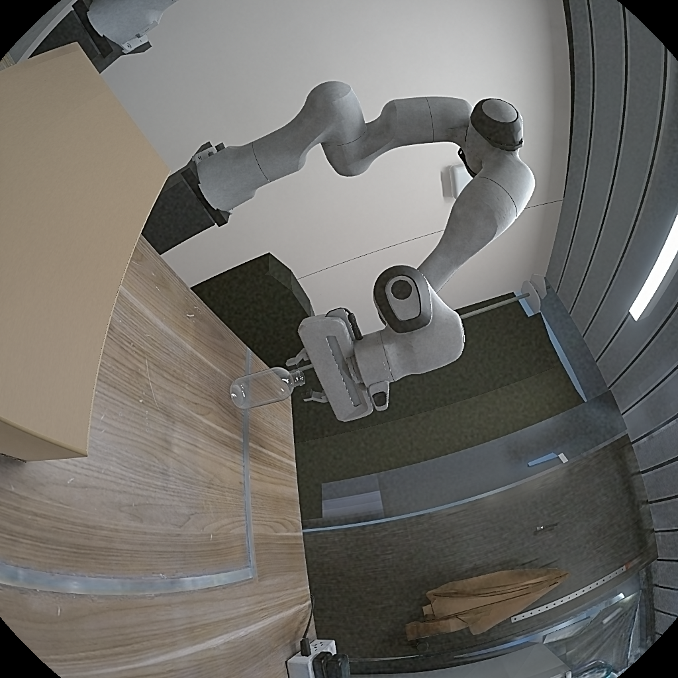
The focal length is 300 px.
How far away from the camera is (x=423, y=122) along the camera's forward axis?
1.585 feet

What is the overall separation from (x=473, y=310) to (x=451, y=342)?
5.916ft

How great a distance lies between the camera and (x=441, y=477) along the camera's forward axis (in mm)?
1523

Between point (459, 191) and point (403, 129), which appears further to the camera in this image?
point (459, 191)

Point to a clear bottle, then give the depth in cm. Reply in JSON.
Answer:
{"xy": [275, 383], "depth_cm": 50.3}

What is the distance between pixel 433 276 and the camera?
558mm

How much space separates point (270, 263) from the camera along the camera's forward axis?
4.846ft

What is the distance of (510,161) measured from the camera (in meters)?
0.420

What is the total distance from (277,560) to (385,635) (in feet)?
4.669

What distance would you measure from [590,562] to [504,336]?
1583 millimetres

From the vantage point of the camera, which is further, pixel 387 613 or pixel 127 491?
pixel 387 613

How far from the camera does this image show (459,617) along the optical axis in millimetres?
968

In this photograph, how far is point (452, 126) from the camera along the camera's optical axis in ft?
1.575

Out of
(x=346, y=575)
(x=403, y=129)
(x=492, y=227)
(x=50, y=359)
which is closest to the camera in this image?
(x=50, y=359)

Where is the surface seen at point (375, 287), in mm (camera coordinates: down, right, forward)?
(-83, 58, 475)

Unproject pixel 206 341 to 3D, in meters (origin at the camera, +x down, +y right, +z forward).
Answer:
(0.005, -0.235, 0.501)

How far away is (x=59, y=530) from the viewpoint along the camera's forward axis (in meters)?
0.147

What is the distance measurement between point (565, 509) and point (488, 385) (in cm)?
92.1
